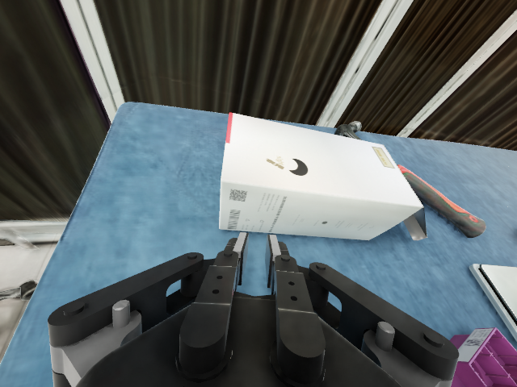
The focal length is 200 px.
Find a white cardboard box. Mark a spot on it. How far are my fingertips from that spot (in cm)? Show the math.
Where the fingertips would meet: at (256, 249), depth ≈ 14.8 cm
White cardboard box: at (290, 160), depth ≈ 19.0 cm
Forward = object depth − fingertip depth = 19.0 − 14.8 = 4.2 cm
Right of the fingertips ≈ 3.2 cm
Down from the fingertips ≈ -7.5 cm
Distance = √(forward² + right² + down²) = √(4.2² + 3.2² + (-7.5)²) = 9.2 cm
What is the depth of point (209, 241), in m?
0.206
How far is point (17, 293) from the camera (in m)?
0.629
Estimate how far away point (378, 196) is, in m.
0.186
